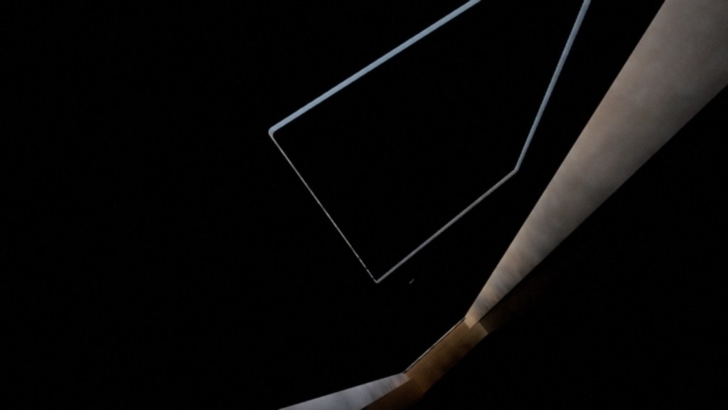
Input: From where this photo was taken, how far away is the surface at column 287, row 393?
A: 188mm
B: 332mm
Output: A
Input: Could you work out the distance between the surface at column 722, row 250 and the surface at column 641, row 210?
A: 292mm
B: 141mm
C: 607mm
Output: B
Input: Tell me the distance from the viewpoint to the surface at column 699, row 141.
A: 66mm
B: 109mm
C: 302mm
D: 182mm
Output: D
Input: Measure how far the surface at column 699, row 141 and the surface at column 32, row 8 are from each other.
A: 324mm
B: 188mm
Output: A
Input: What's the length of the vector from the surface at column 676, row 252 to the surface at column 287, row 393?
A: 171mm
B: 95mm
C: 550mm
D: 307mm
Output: D
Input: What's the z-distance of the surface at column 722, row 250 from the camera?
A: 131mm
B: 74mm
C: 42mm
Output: A
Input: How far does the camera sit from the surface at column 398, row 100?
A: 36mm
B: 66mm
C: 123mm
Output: B
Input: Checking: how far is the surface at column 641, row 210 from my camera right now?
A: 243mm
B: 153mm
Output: A
